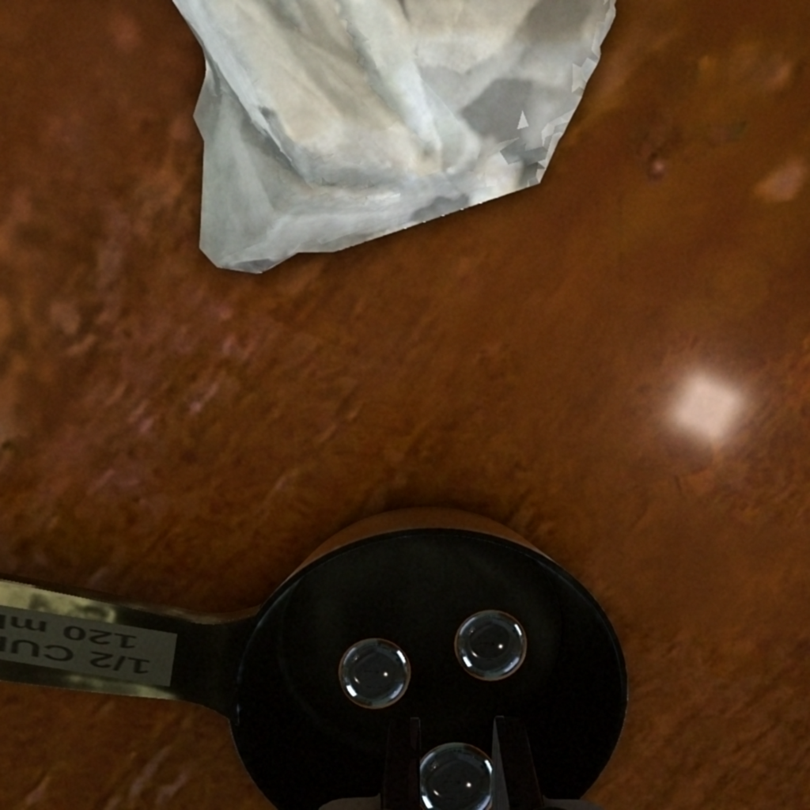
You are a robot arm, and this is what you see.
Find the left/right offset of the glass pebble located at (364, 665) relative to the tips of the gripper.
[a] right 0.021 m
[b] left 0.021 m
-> [b]
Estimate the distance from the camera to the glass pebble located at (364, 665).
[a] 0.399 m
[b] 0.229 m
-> [b]
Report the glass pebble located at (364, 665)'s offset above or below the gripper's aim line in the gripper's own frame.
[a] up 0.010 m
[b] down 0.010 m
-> [a]
